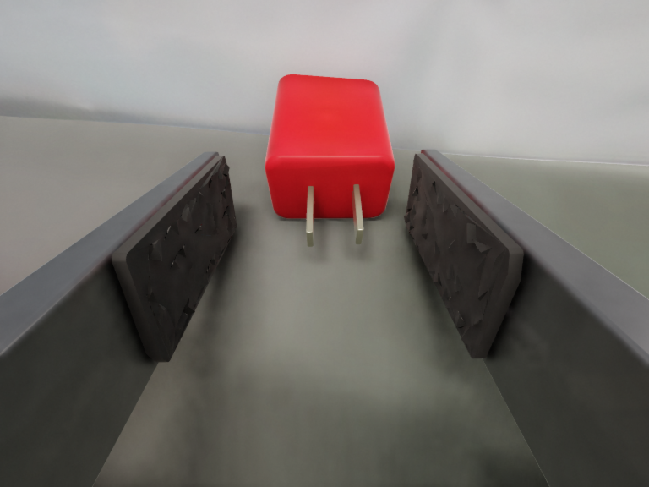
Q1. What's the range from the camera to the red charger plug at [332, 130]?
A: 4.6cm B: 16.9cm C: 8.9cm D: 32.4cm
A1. C

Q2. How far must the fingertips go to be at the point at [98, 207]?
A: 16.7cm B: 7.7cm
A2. B

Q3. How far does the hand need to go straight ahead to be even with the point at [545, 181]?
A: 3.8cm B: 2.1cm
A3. B

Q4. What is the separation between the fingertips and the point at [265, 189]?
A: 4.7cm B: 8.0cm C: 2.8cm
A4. C

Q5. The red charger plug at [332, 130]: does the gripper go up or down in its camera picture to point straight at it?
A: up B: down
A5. A

